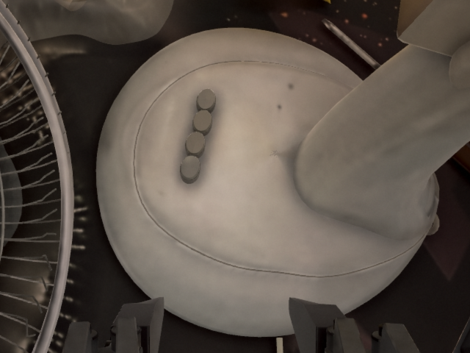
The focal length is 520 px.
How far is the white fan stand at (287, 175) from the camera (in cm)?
31.1
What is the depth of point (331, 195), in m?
0.32
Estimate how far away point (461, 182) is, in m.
0.42
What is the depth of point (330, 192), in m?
0.32
